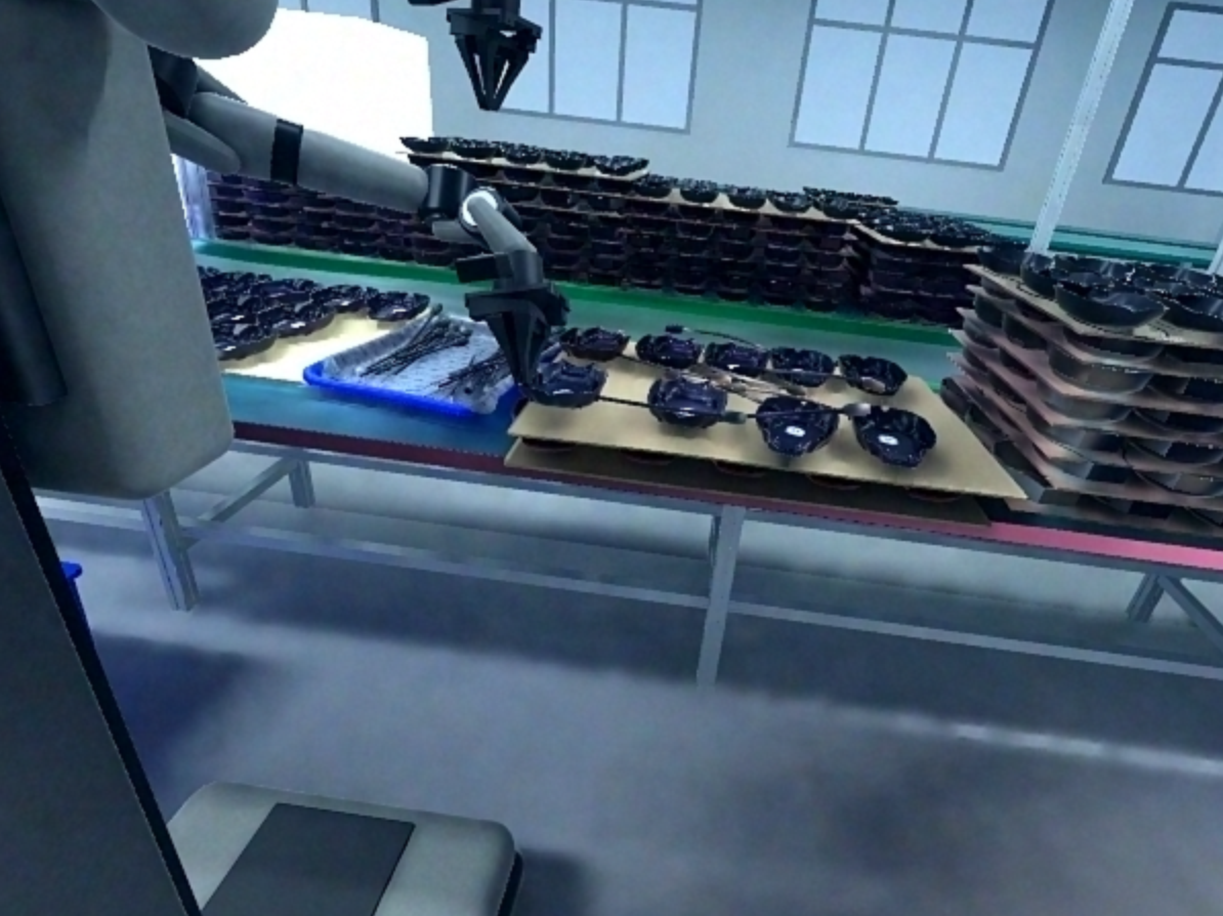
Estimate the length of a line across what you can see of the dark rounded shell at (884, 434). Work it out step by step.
Actual span: about 9.7 cm
Opposite edges: (852, 429), (936, 443)
Span in the image = sqrt((936 - 852)^2 + (443 - 429)^2) = 85 px
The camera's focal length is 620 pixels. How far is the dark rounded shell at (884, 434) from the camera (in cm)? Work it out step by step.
Distance = focal length * actual span / span in the image = 620 * 9.7 / 85 = 70.8 cm
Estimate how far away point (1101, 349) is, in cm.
65.7
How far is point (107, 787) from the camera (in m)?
0.427
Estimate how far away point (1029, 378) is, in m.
0.800
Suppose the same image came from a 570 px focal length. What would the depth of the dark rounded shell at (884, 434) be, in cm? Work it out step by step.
Distance = focal length * actual span / span in the image = 570 * 9.7 / 85 = 65.0 cm
